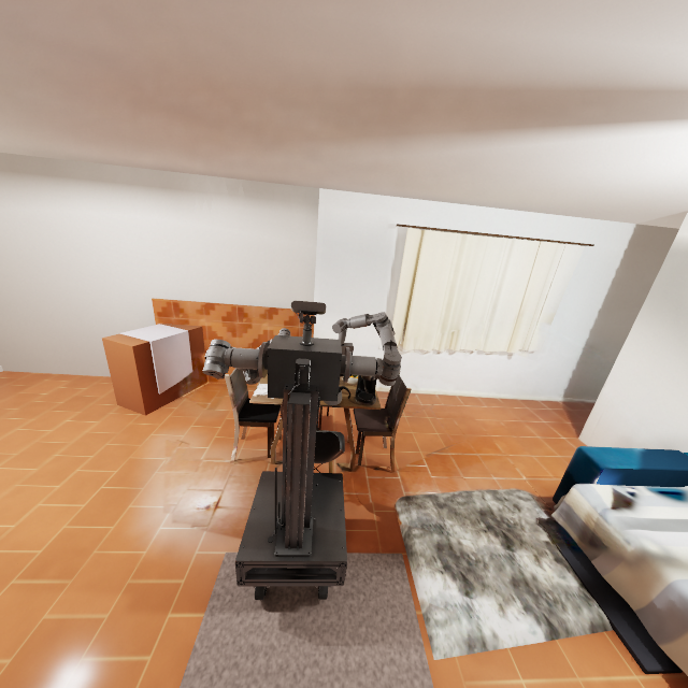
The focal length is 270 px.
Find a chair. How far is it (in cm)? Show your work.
Location: (382, 418)
Edges: (353, 413), (398, 423)
Span in pixels = sqrt((398 - 353)**2 + (423 - 413)**2) = 46 px
True span ~ 39.2 cm
Depth = focal length * true span / span in pixels = 270 * 39.2 / 46 = 230.1 cm
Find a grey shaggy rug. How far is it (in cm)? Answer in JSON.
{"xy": [530, 588], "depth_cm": 155.2}
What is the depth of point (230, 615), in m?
1.338
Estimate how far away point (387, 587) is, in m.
1.510
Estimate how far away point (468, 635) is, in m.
1.337
